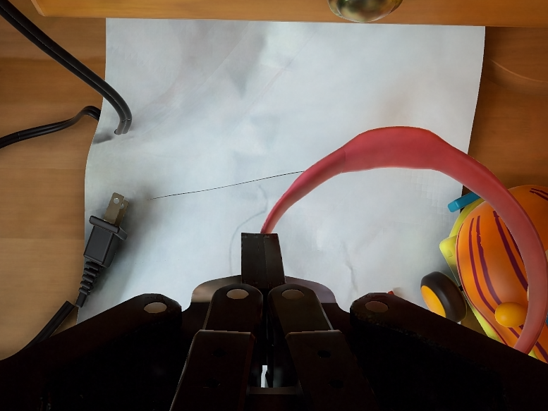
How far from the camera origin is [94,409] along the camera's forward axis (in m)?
0.122

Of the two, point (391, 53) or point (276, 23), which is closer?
point (276, 23)

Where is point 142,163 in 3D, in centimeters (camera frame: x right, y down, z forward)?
(-7.3, -2.3, 33.3)

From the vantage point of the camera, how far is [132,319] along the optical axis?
0.129m

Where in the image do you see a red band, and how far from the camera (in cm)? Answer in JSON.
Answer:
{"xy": [348, 158], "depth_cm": 19.1}

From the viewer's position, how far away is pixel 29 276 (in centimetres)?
33.2

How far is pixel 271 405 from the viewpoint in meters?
0.109

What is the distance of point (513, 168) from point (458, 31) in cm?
8.7

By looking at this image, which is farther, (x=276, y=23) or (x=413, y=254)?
(x=413, y=254)

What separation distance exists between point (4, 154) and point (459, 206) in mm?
258

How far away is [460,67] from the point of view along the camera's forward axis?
13.85 inches

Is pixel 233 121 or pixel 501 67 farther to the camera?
pixel 501 67

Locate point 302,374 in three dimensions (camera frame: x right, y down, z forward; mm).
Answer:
(5, 29, 107)

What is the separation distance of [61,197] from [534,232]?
0.254 metres

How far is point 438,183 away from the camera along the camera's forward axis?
358mm

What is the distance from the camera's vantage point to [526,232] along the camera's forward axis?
187 millimetres

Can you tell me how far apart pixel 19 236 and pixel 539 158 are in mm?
305

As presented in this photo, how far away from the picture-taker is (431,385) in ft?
0.441
